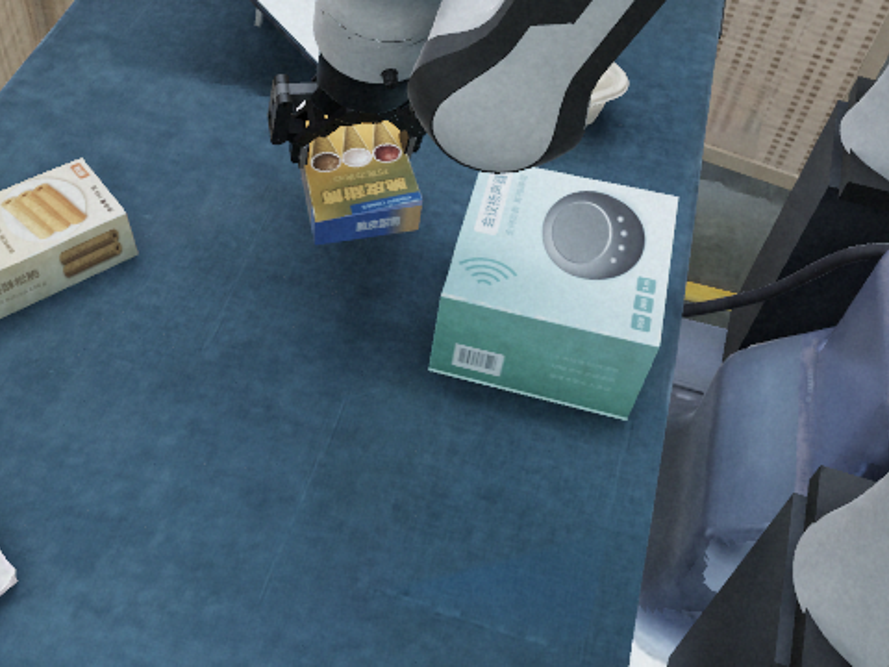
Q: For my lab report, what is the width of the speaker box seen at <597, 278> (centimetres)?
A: Side to side, the width of the speaker box seen at <597, 278> is about 16.1 centimetres.
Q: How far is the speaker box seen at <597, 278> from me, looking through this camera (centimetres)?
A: The camera's distance to the speaker box seen at <597, 278> comes out to 76.8 centimetres.
